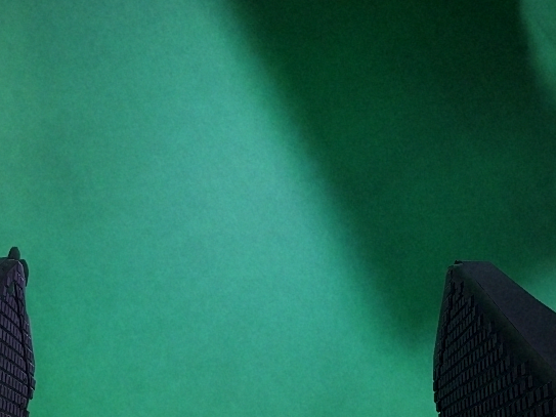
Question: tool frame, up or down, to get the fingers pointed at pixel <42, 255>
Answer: down

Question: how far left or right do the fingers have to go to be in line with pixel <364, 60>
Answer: 38 mm right

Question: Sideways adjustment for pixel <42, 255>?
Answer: 46 mm left

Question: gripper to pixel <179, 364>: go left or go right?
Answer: left

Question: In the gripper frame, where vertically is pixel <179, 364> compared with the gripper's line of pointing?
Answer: 53 mm down

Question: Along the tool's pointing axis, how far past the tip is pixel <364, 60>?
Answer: 143 mm

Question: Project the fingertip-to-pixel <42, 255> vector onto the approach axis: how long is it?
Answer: 68 mm

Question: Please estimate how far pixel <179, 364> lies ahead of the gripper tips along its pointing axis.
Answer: 58 mm

